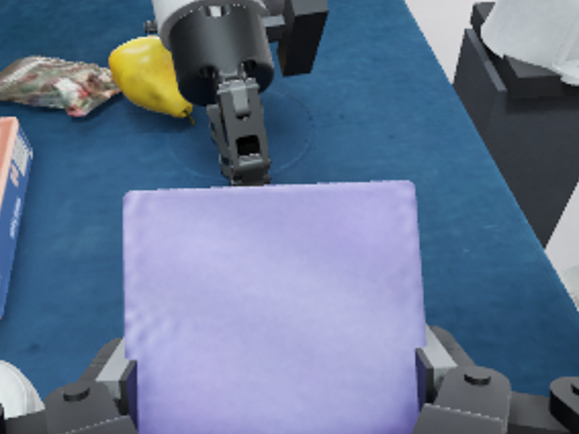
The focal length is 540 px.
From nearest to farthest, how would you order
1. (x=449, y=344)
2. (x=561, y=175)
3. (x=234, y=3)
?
(x=449, y=344) → (x=234, y=3) → (x=561, y=175)

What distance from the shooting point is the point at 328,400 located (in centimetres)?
12.2

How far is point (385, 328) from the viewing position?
12.4cm

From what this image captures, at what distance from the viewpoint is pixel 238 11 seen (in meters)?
0.382

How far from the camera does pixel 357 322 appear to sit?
0.407ft

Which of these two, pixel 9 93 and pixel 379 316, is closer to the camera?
pixel 379 316

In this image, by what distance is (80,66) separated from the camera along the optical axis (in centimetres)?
60.8

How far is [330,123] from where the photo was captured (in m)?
0.563

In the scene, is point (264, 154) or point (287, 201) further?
point (264, 154)

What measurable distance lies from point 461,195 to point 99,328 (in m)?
0.326

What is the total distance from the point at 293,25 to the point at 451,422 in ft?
1.138

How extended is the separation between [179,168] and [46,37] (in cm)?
34.6

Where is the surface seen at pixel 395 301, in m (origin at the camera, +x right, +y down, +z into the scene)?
(0.024, 0.019, 0.125)

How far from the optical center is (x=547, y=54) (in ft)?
1.866

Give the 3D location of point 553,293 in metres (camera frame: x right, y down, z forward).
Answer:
(0.200, 0.058, 0.414)

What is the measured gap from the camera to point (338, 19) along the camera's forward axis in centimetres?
71.4
